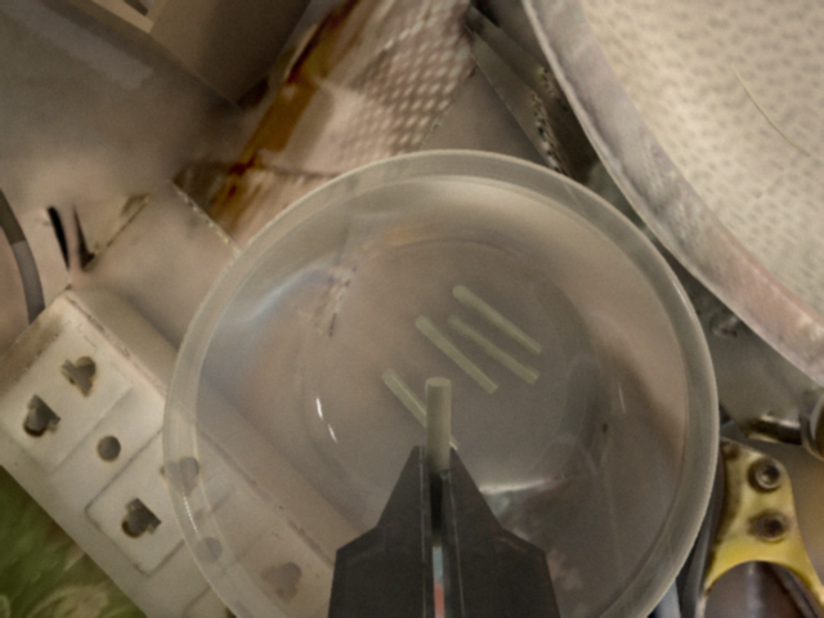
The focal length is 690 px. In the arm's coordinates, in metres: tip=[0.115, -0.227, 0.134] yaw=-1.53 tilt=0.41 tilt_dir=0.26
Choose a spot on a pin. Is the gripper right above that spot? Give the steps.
Pin: at (440, 335)
Where the gripper would land: (448, 393)
Error right in the image ≈ -0.002 m
Error up in the image ≈ 0.016 m
Image right, in the arm's axes = (cos(yaw), sin(yaw)) = (cos(-1.53), sin(-1.53)) = (0.041, -0.999)
Image up, in the arm's axes = (-sin(yaw), cos(yaw)) = (0.999, 0.041)
Move = error right * image right + error up * image up = -0.002 * (0.041, -0.999) + 0.016 * (0.999, 0.041) = (0.016, 0.003) m
Goal = tip + move = (0.115, -0.227) + (0.016, 0.003) = (0.131, -0.224) m
Distance to move = sqrt(0.016^2 + 0.003^2) = 0.016 m
Lined up (within 0.02 m)? 0.016 < 0.02, so yes
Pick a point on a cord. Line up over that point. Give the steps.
Cord: at (13, 228)
Where the gripper would land: (448, 393)
Error right in the image ≈ -0.126 m
Error up in the image ≈ 0.047 m
Image right, in the arm's axes = (cos(yaw), sin(yaw)) = (cos(-1.53), sin(-1.53)) = (0.041, -0.999)
Image up, in the arm's axes = (-sin(yaw), cos(yaw)) = (0.999, 0.041)
Move = error right * image right + error up * image up = -0.126 * (0.041, -0.999) + 0.047 * (0.999, 0.041) = (0.042, 0.128) m
Goal = tip + move = (0.115, -0.227) + (0.042, 0.128) = (0.157, -0.099) m
Distance to move = sqrt(0.042^2 + 0.128^2) = 0.135 m
Lined up before the move (within 0.02 m)? 0.135 >= 0.02, so no
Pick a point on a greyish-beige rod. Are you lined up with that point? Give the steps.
Greyish-beige rod: at (398, 386)
Where the gripper would land: (448, 393)
Error right in the image ≈ -0.014 m
Error up in the image ≈ 0.002 m
Image right, in the arm's axes = (cos(yaw), sin(yaw)) = (cos(-1.53), sin(-1.53)) = (0.041, -0.999)
Image up, in the arm's axes = (-sin(yaw), cos(yaw)) = (0.999, 0.041)
Move = error right * image right + error up * image up = -0.014 * (0.041, -0.999) + 0.002 * (0.999, 0.041) = (0.001, 0.014) m
Goal = tip + move = (0.115, -0.227) + (0.001, 0.014) = (0.116, -0.213) m
Distance to move = sqrt(0.001^2 + 0.014^2) = 0.014 m
Lined up (within 0.02 m)? 0.014 < 0.02, so yes
